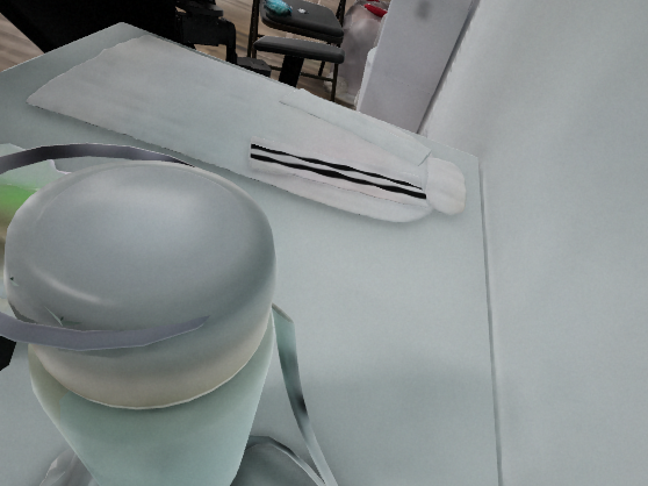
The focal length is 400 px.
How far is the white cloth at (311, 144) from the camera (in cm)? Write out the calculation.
True span: about 51.1 cm
Endpoints: (76, 65), (466, 197)
Span in pixels = sqrt((466 - 76)^2 + (197 - 65)^2) = 412 px
Depth = focal length * true span / span in pixels = 400 * 51.1 / 412 = 49.6 cm
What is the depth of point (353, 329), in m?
0.372
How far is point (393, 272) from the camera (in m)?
0.438
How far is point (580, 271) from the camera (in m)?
0.324
